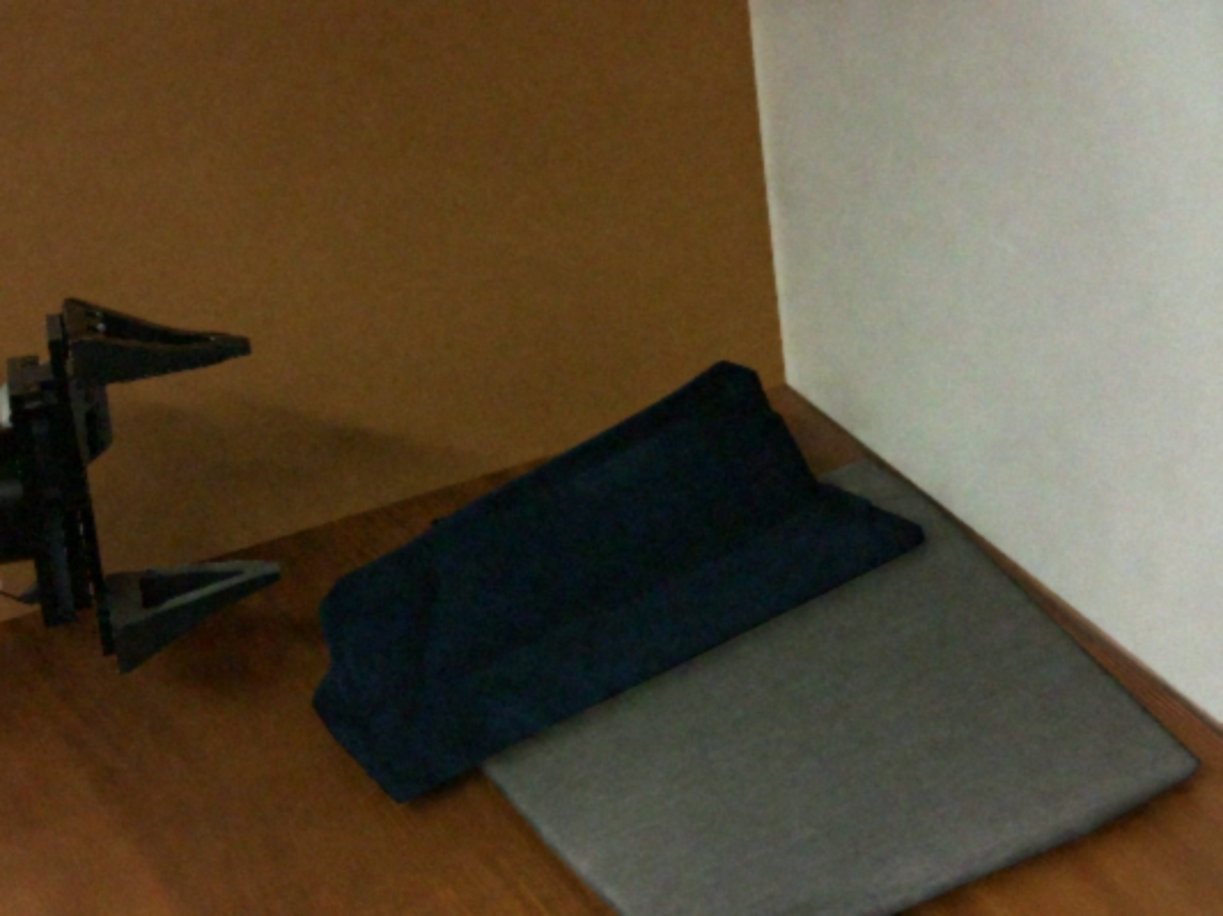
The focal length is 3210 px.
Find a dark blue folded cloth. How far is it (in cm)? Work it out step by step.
Position in the image: (703, 480)
Endpoints: (313, 706), (805, 460)
Span in pixels = sqrt((805 - 313)^2 + (706 - 460)^2) = 550 px
True span ≈ 26.3 cm
Distance from the camera = focal length * true span / span in pixels = 3210 * 26.3 / 550 = 153.5 cm
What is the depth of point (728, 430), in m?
1.496
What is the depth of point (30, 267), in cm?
148.4
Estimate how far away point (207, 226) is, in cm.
150.9
